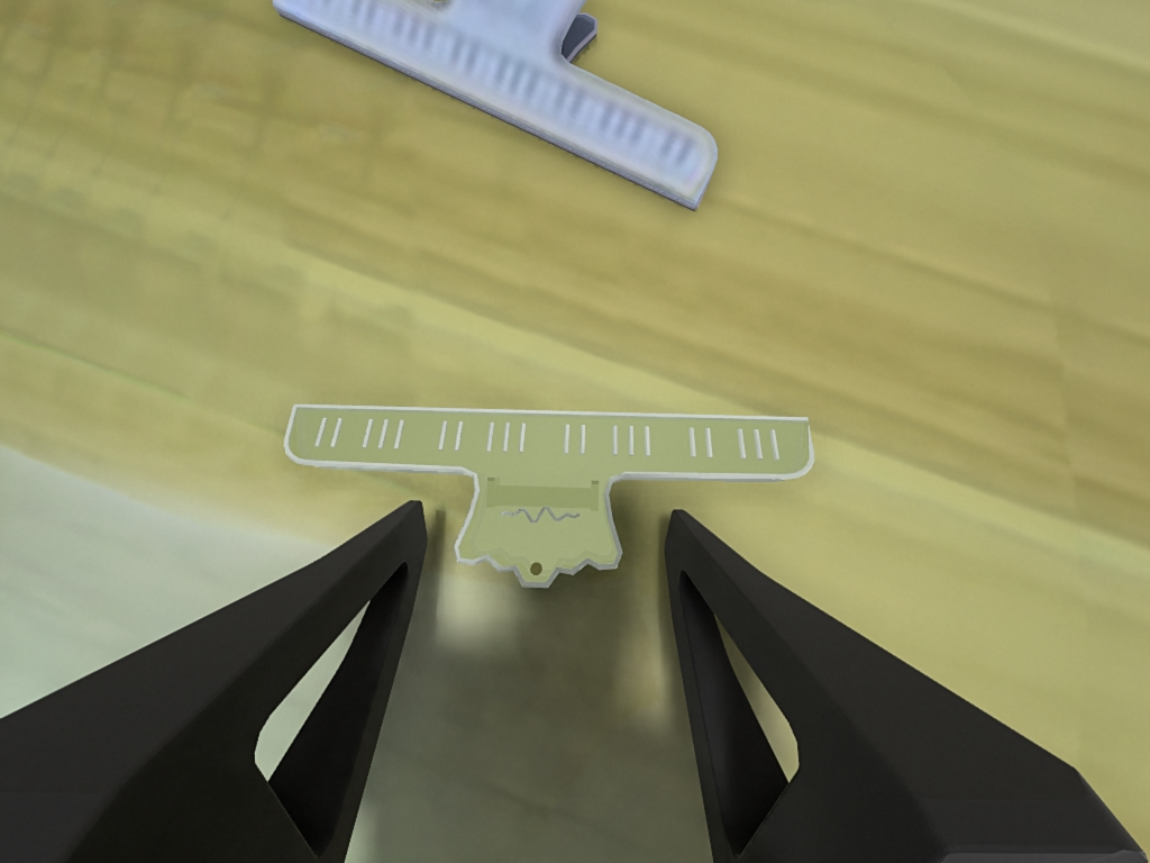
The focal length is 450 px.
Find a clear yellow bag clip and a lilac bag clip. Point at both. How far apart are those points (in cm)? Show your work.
Clear yellow bag clip: pixel (557, 462), depth ~ 12.2 cm
Lilac bag clip: pixel (537, 39), depth ~ 13.0 cm
Difference in the image plane ~ 12.0 cm
Depth difference = 13.0 - 12.2 = 0.8 cm
Straight-line distance = sqrt(difference in the image plane**2 + depth difference**2) = sqrt(12.0**2 + 0.8**2) = 12.0 cm
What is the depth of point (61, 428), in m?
0.136
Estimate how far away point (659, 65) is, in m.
0.140
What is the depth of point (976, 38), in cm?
13.8
